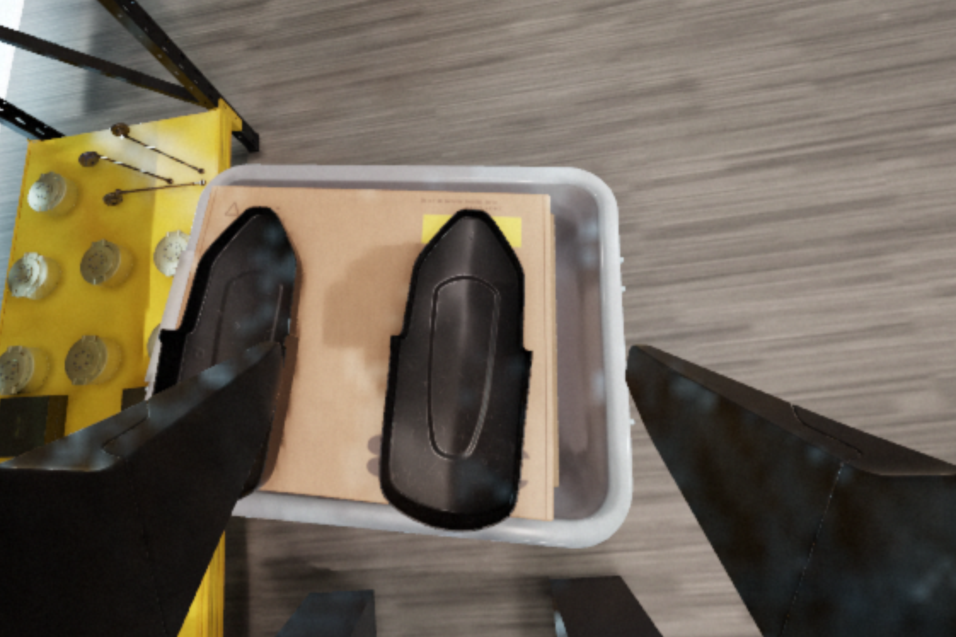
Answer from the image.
- the point at (x=334, y=421) in-plane gripper correction: 10.1 cm to the left, then 25.6 cm down
- fingers-to-point at (x=447, y=491) vertical offset, gripper frame: 29.8 cm down
- L/R of the point at (x=541, y=249) w.r.t. gripper: right
